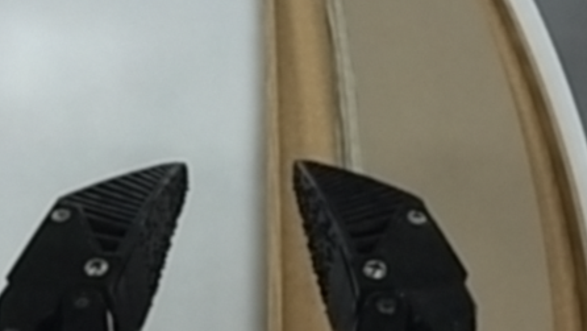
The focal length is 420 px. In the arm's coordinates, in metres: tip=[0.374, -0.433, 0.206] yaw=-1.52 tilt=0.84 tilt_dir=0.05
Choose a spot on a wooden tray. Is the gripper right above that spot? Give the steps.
Wooden tray: at (579, 253)
Going straight down, the gripper lands at: (246, 250)
Offset right in the picture ≈ 0.266 m
Offset up in the picture ≈ -0.033 m
Picture right, in the arm's axes = (cos(yaw), sin(yaw)) = (cos(-1.52), sin(-1.52)) = (0.051, -0.999)
Picture up, in the arm's axes = (-sin(yaw), cos(yaw)) = (0.999, 0.051)
Move = offset right · picture right + offset up · picture up = 0.266 · (0.051, -0.999) + (-0.033) · (0.999, 0.051) = (-0.019, -0.267) m
Target = tip + move = (0.374, -0.433) + (-0.019, -0.267) = (0.355, -0.700) m
Distance to move = √((-0.019)² + (-0.267)²) = 0.268 m
Lined up (within 0.02 m)? 0.268 ≥ 0.02, so no
